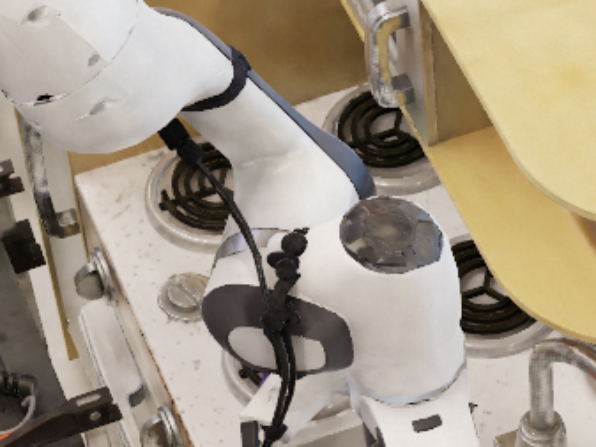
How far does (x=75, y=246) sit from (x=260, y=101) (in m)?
0.882

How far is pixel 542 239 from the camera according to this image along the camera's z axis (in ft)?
7.982

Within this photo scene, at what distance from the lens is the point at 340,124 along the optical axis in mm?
2844

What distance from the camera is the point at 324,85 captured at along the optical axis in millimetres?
2884

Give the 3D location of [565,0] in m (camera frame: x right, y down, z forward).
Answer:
(0.196, -0.163, 2.354)

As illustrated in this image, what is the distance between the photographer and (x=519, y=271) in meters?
2.413

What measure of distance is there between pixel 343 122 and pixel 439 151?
0.352m

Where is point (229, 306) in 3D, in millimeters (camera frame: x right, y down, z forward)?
(-47, 57, 2202)

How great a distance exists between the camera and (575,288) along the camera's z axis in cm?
239.7

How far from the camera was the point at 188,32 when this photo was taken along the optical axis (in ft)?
7.066

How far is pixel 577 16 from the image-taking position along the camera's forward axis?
234.2cm

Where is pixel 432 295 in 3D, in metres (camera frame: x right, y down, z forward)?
(0.091, 0.049, 2.174)

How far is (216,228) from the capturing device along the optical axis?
2.777 m

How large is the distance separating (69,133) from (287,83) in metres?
0.793

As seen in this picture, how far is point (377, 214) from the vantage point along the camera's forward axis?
2.179 metres
